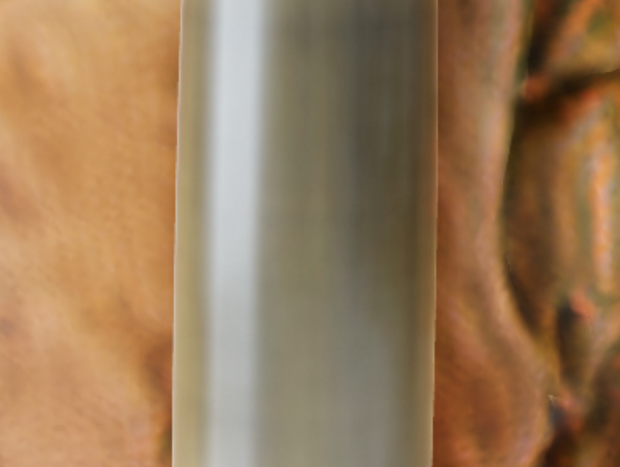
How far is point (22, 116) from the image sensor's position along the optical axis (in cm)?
11.7

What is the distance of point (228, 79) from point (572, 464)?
0.181 ft

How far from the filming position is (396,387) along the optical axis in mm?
112

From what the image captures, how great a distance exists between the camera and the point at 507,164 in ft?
0.414

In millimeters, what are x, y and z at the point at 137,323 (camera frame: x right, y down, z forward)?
(-14, 7, 125)

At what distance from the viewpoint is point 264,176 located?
0.344ft

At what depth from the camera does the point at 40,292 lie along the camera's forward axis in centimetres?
12.2

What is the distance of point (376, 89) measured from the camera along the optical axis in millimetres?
104

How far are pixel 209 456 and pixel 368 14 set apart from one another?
3.5 centimetres

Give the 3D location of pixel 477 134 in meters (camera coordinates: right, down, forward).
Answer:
(0.013, -0.008, 0.123)

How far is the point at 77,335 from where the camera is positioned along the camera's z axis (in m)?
0.124

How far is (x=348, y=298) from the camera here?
0.108 m

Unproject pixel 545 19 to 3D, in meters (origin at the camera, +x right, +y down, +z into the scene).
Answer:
(0.019, -0.017, 0.123)

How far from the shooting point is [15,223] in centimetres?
12.0
